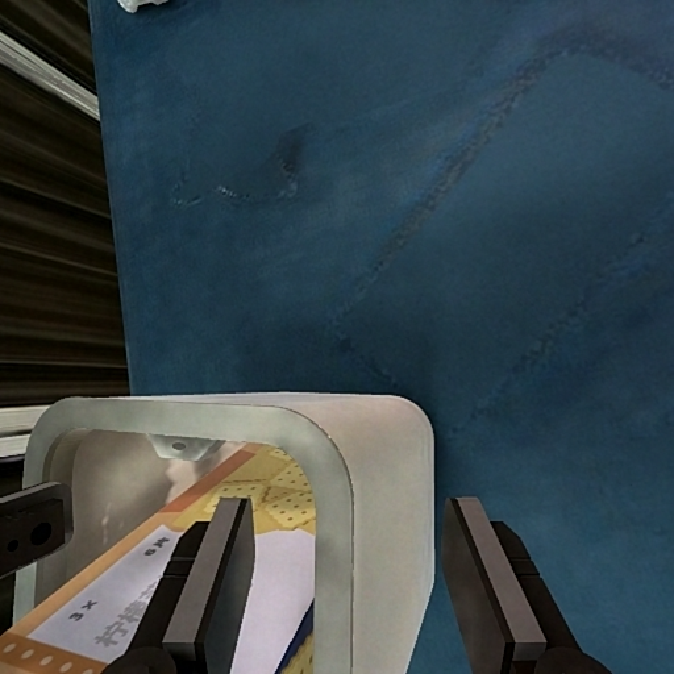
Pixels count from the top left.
Question: Say whether the point at 561,338 is left of the gripper. Return a boolean.
Answer: False

Question: Say whether the point at 141,86 is left of the gripper. Return a boolean.
Answer: True

Question: Say whether the point at 367,54 is left of the gripper. Return a boolean.
Answer: False

Question: How far is it, along the gripper's heading, from the fingertips to the point at 561,338?
Answer: The point at 561,338 is 15.6 centimeters ahead.

